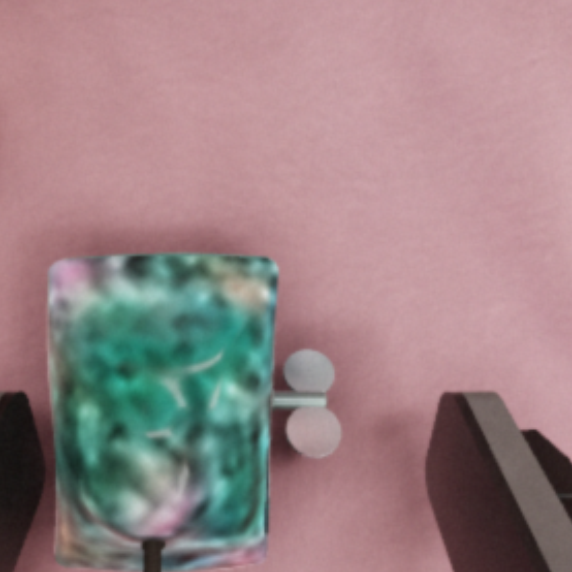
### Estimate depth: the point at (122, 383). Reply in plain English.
The camera sees the point at (122, 383) at a depth of 7.5 centimetres.

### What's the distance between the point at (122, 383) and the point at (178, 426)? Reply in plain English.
The Euclidean distance from the point at (122, 383) to the point at (178, 426) measures 1.0 centimetres.

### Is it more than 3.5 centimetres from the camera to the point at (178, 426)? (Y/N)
Y

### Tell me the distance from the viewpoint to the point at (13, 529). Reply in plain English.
The range from the camera to the point at (13, 529) is 7.8 centimetres.

